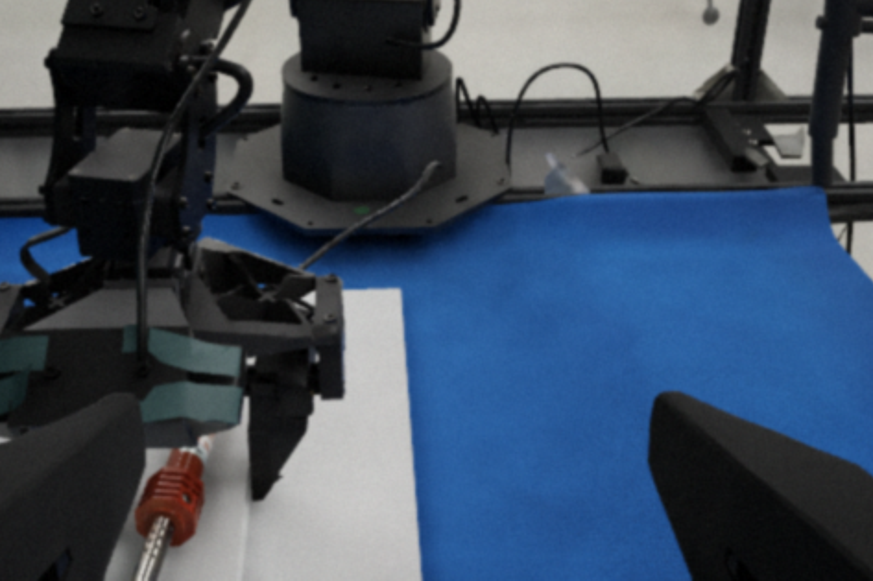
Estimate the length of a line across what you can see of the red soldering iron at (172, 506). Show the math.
Physical span ~ 2.6 cm
Endpoints: (140, 497), (199, 514)
Span in the image = sqrt((199 - 140)**2 + (514 - 497)**2) = 61 px
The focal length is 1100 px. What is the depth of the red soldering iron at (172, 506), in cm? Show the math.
Distance = focal length * physical span / span in the image = 1100 * 2.6 / 61 = 46.9 cm
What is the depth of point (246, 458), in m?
0.518
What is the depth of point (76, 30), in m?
0.402
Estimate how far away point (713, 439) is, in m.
0.123
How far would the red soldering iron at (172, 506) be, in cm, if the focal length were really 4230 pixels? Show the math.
Distance = focal length * physical span / span in the image = 4230 * 2.6 / 61 = 180.3 cm
